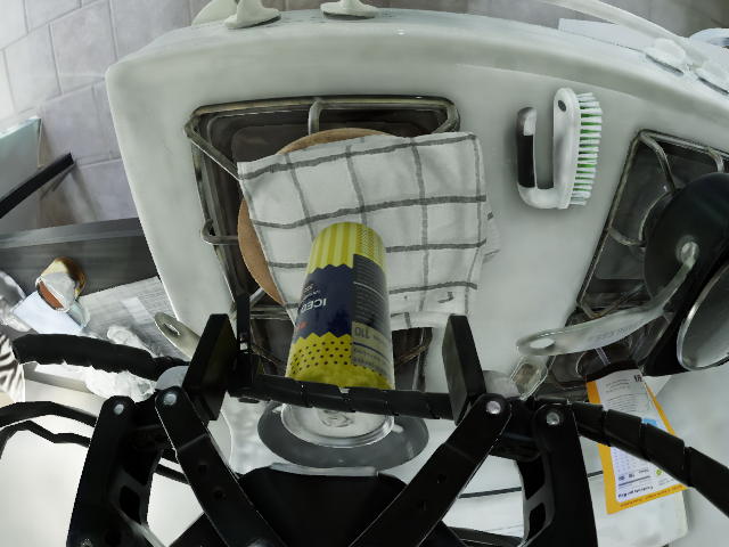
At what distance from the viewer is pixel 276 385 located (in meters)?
0.148

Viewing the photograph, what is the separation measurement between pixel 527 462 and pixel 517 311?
1.016 feet

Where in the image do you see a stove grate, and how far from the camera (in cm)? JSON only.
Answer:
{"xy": [198, 141], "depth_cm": 24.7}

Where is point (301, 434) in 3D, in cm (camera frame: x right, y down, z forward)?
(-3.2, 8.2, 17.8)

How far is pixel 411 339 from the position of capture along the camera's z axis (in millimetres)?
446

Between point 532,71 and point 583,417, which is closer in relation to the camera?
point 583,417

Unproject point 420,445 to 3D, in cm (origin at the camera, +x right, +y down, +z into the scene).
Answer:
(7.0, 21.4, 43.2)

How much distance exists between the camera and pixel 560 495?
78 millimetres

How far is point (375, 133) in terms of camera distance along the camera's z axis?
236 millimetres

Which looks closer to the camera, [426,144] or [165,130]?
[426,144]

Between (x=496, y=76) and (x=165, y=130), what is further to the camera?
(x=165, y=130)

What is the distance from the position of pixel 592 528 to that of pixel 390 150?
22.0 centimetres

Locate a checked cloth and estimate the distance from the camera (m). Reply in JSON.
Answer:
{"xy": [433, 247], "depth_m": 0.274}

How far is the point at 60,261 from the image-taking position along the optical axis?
21.17 inches

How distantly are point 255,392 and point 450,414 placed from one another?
0.261 feet

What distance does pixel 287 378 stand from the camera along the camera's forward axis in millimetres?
153

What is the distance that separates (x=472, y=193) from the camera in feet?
0.795

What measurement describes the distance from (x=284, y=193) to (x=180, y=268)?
176 mm

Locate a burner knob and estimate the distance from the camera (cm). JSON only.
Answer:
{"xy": [335, 10], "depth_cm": 25.3}

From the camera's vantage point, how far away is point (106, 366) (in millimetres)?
113
